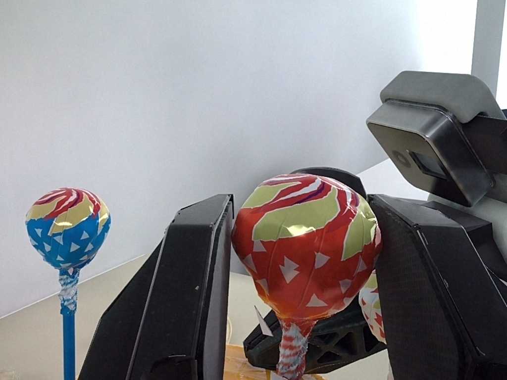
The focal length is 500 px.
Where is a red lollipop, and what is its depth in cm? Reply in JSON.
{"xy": [284, 234], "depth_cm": 8.2}
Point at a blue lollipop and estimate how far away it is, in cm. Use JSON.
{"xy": [55, 230], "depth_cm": 14.2}
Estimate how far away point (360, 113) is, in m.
1.936
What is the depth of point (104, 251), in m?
0.869
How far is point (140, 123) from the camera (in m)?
0.911
